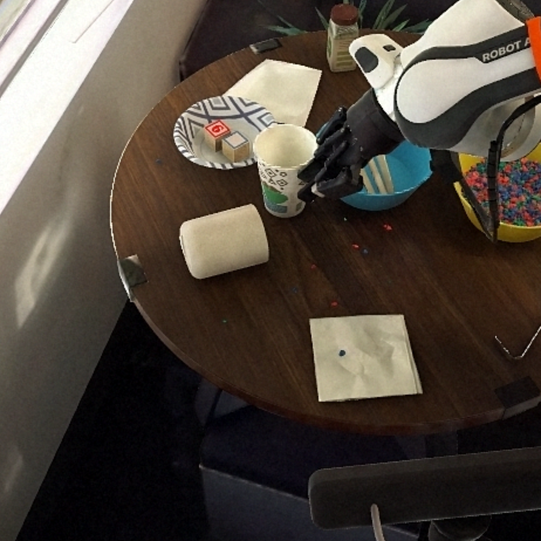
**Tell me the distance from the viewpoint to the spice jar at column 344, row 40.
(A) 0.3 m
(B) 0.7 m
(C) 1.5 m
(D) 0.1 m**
(C)

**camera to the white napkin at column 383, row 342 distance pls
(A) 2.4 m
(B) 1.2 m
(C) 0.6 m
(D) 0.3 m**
(B)

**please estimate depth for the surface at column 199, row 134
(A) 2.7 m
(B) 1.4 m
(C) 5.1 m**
(B)

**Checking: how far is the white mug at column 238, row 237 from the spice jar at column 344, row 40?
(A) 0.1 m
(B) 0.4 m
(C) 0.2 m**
(B)

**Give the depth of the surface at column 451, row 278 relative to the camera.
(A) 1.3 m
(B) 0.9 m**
(A)

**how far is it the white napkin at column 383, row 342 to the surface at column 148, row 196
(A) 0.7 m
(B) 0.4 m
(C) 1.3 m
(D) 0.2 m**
(B)

